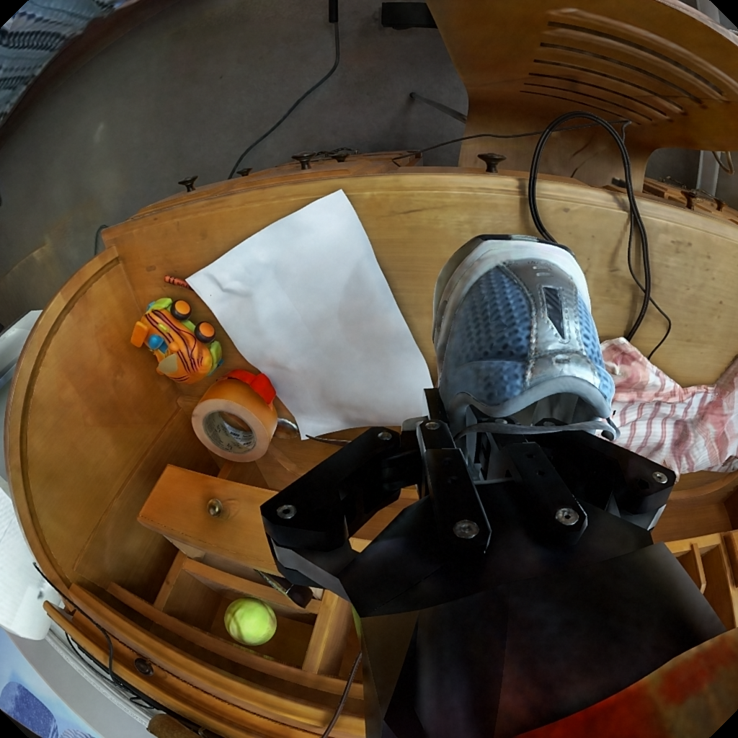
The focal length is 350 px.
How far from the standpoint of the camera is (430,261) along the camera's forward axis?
1.007 feet

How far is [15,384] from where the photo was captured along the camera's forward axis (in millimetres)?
232

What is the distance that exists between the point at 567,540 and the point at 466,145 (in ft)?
2.126

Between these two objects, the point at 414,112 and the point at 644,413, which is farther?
the point at 414,112

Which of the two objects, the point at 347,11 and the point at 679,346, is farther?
the point at 347,11

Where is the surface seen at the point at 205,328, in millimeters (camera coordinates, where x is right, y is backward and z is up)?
(-204, -395, 51)

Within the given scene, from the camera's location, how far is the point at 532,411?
219 mm

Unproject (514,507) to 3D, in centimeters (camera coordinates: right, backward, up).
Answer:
(4.0, -8.3, -3.7)

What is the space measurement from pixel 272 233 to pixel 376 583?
0.320 meters

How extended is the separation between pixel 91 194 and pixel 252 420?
151.6 centimetres

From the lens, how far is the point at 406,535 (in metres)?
0.080

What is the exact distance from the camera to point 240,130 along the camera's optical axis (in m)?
0.856

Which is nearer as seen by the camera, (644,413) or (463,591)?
(463,591)

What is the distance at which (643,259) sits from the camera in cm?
24.0

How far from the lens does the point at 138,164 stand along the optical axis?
95.7 centimetres

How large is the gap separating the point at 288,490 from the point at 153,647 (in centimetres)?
35.0

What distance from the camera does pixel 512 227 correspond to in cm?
26.8
